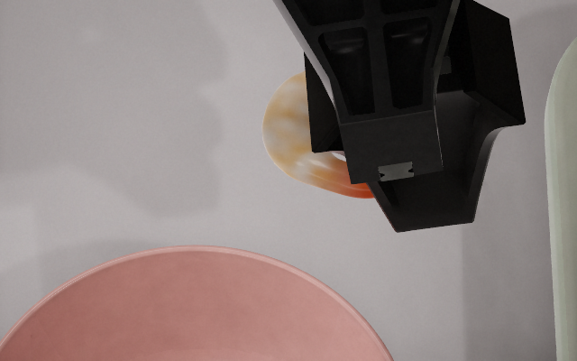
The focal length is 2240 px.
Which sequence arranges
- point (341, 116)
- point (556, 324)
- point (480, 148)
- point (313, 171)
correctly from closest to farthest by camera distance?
point (341, 116) → point (480, 148) → point (313, 171) → point (556, 324)

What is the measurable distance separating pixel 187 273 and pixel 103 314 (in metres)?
0.029

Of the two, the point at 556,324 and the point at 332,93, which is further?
the point at 556,324

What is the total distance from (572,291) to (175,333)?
0.407 ft

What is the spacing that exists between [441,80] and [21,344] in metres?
0.210

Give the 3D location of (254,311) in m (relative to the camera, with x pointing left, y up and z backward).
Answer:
(0.010, -0.040, -0.679)

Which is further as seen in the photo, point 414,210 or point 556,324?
point 556,324

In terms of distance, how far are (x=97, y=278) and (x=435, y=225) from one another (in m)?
0.146

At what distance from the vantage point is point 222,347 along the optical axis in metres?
0.689

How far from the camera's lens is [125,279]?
66.8cm

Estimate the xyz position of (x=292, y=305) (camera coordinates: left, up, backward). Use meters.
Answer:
(-0.001, -0.037, -0.670)

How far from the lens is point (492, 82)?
0.488 meters

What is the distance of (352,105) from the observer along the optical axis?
1.529 feet

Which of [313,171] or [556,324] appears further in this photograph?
[556,324]

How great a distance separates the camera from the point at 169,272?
26.36 inches

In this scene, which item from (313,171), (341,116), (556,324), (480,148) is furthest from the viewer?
(556,324)

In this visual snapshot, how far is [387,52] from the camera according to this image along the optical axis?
18.57 inches

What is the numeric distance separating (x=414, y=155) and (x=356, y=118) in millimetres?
16

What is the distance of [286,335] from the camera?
68.0 centimetres

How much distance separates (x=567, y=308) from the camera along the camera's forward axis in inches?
25.52

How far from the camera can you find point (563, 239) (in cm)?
65.8

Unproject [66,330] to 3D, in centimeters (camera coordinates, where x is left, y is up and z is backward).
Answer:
(6.7, -4.5, -67.0)

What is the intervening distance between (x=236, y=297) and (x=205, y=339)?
20mm
